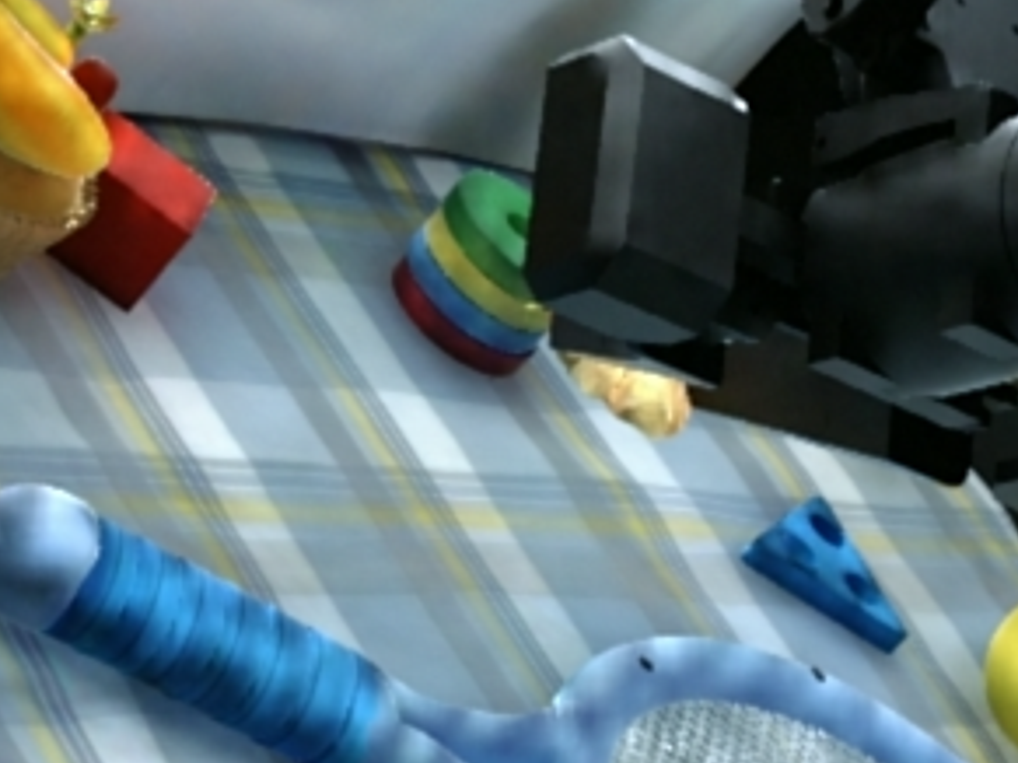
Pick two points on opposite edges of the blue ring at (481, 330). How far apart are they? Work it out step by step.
Physical size ≈ 4.2 cm
Edges: (409, 248), (528, 349)
Size in the image = √((528 − 409)² + (349 − 248)²) = 156 px
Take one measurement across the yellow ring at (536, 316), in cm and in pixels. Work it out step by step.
Physical size ≈ 4.1 cm
Edges: (426, 227), (538, 332)
Size in the image = √((538 − 426)² + (332 − 227)²) = 154 px
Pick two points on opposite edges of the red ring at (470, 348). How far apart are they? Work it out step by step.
Physical size ≈ 4.2 cm
Edges: (392, 281), (519, 370)
Size in the image = √((519 − 392)² + (370 − 281)²) = 155 px
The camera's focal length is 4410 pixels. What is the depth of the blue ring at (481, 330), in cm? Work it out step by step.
Depth = focal length × physical size / size in the image = 4410 × 4.2 / 156 = 118.7 cm
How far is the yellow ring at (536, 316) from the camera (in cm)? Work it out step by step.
Depth = focal length × physical size / size in the image = 4410 × 4.1 / 154 = 117.4 cm
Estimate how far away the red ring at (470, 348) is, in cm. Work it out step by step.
Depth = focal length × physical size / size in the image = 4410 × 4.2 / 155 = 119.5 cm
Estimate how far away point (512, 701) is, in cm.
106.2
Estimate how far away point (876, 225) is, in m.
1.00
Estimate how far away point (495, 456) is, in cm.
115.1
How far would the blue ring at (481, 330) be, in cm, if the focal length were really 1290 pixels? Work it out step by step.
Depth = focal length × physical size / size in the image = 1290 × 4.2 / 156 = 34.7 cm
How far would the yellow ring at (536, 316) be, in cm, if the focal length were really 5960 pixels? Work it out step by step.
Depth = focal length × physical size / size in the image = 5960 × 4.1 / 154 = 158.7 cm
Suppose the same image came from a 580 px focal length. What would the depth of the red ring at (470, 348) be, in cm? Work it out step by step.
Depth = focal length × physical size / size in the image = 580 × 4.2 / 155 = 15.7 cm
